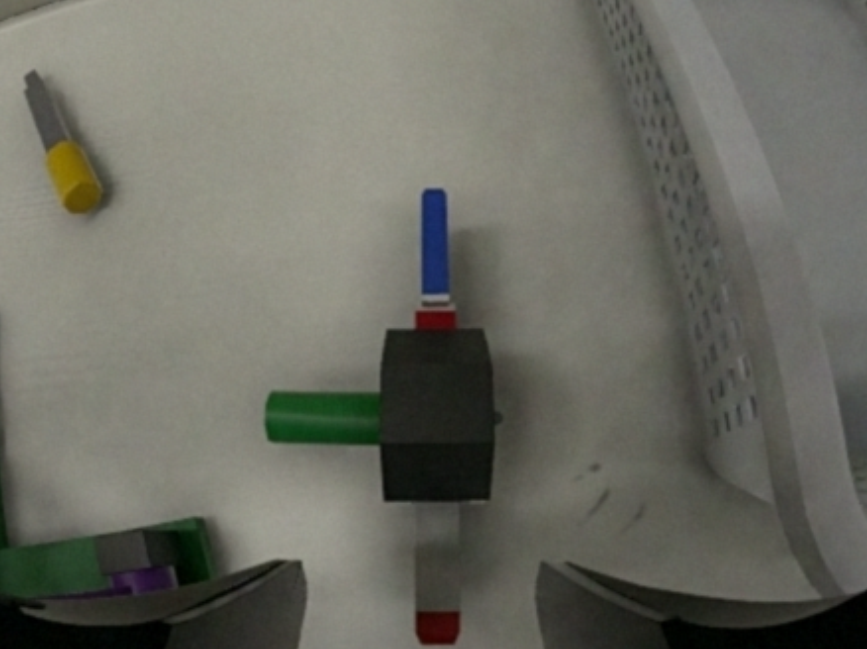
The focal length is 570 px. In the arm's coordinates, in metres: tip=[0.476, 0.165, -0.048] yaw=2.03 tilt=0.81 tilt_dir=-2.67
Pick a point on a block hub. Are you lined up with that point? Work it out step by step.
Block hub: pixel (432, 628)
Where the gripper would land if lowered straight down: (418, 543)
Offset right in the image: about 0.003 m
Offset up in the image: about -0.023 m
Image right, in the arm's axes = (cos(yaw), sin(yaw)) = (cos(2.03), sin(2.03)) = (-0.443, 0.896)
Image up, in the arm's axes = (-sin(yaw), cos(yaw)) = (-0.896, -0.443)
Move = offset right * image right + offset up * image up = 0.003 * (-0.443, 0.896) + (-0.023) * (-0.896, -0.443) = (0.019, 0.013) m
New position = tip + move = (0.476, 0.165) + (0.019, 0.013) = (0.495, 0.178) m
Distance to move = sqrt(0.019^2 + 0.013^2) = 0.023 m
Lined up (within 0.02 m)? 0.023 >= 0.02, so no
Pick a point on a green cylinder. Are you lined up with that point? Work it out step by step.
Green cylinder: pixel (307, 420)
Where the gripper would land if lowered straight down: (418, 543)
Offset right in the image: about -0.031 m
Offset up in the image: about 0.033 m
Image right, in the arm's axes = (cos(yaw), sin(yaw)) = (cos(2.03), sin(2.03)) = (-0.443, 0.896)
Image up, in the arm's axes = (-sin(yaw), cos(yaw)) = (-0.896, -0.443)
Move = offset right * image right + offset up * image up = -0.031 * (-0.443, 0.896) + 0.033 * (-0.896, -0.443) = (-0.016, -0.042) m
New position = tip + move = (0.476, 0.165) + (-0.016, -0.042) = (0.460, 0.123) m
Distance to move = sqrt((-0.016)^2 + (-0.042)^2) = 0.045 m
Lined up (within 0.02 m)? 0.045 >= 0.02, so no
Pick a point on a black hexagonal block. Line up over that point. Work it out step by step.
Black hexagonal block: pixel (434, 404)
Where the gripper would land if lowered straight down: (418, 543)
Offset right in the image: about 0.004 m
Offset up in the image: about 0.035 m
Image right, in the arm's axes = (cos(yaw), sin(yaw)) = (cos(2.03), sin(2.03)) = (-0.443, 0.896)
Image up, in the arm's axes = (-sin(yaw), cos(yaw)) = (-0.896, -0.443)
Move = offset right * image right + offset up * image up = 0.004 * (-0.443, 0.896) + 0.035 * (-0.896, -0.443) = (-0.033, -0.012) m
New position = tip + move = (0.476, 0.165) + (-0.033, -0.012) = (0.443, 0.153) m
Distance to move = sqrt((-0.033)^2 + (-0.012)^2) = 0.035 m
Lined up before the move (within 0.02 m)? 0.035 >= 0.02, so no
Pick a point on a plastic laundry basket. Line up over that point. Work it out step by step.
Plastic laundry basket: pixel (860, 260)
Where the gripper would land if lowered straight down: (418, 543)
Offset right in the image: about 0.197 m
Offset up in the image: about 0.099 m
Image right, in the arm's axes = (cos(yaw), sin(yaw)) = (cos(2.03), sin(2.03)) = (-0.443, 0.896)
Image up, in the arm's axes = (-sin(yaw), cos(yaw)) = (-0.896, -0.443)
Move = offset right * image right + offset up * image up = 0.197 * (-0.443, 0.896) + 0.099 * (-0.896, -0.443) = (-0.176, 0.133) m
New position = tip + move = (0.476, 0.165) + (-0.176, 0.133) = (0.300, 0.298) m
Distance to move = sqrt((-0.176)^2 + 0.133^2) = 0.221 m
Lined up before the move (within 0.02 m)? 0.221 >= 0.02, so no
